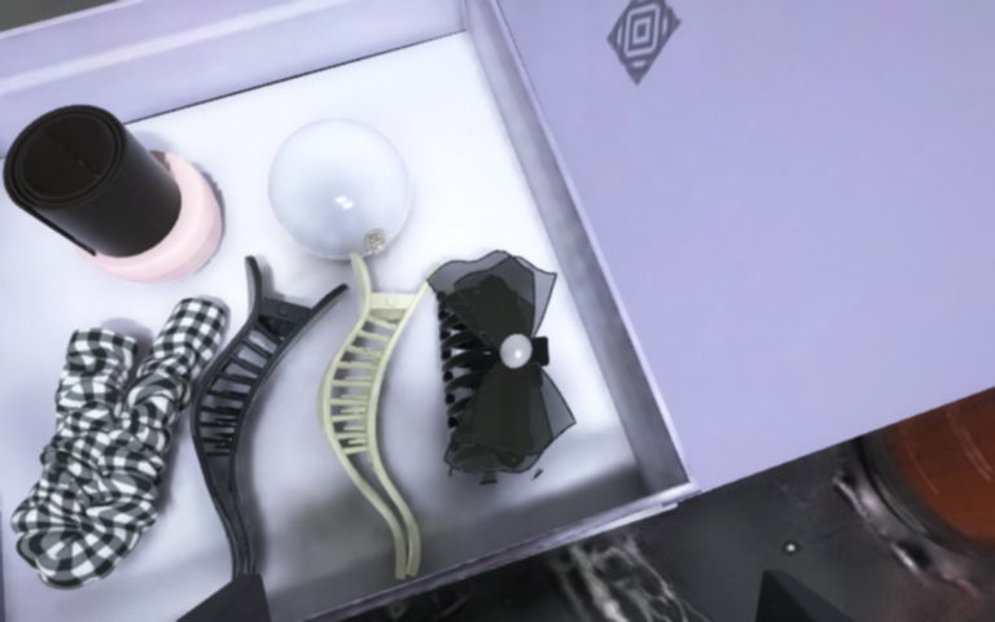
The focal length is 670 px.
Where does the glossy sphere at (368, 200) sit, left or right, with respect to the gripper?
A. left
B. right
=> A. left
Tell me how to nudge the arm so it's aiming right at the pink round container at (194, 249).
A. 11.7 cm to the left, 0.8 cm up
B. 11.7 cm to the right, 0.8 cm up
=> A. 11.7 cm to the left, 0.8 cm up
How far should you strafe to line up with the black cylinder at (56, 170)?
A. 15.3 cm to the right
B. 15.3 cm to the left
=> B. 15.3 cm to the left
Is the robot's tool lined up with the pale yellow-green hair clip at (376, 311), allowing 4 cm of error?
A. Yes
B. No
=> B. No
find the forward offset of pixel (51, 369) from the fingertips along the approach axis
A. 14.3 cm
B. 9.2 cm
=> A. 14.3 cm
Is the black white checked scrunchie at (112, 459) on the gripper's line, within 5 cm?
A. No
B. Yes
=> A. No
How far are the fingers' ends from the black banana hair clip at (277, 314)?
A. 26.3 cm
B. 15.8 cm
=> B. 15.8 cm
am I lined up on pixel (657, 202) to within 3 cm
A. No
B. Yes
=> A. No
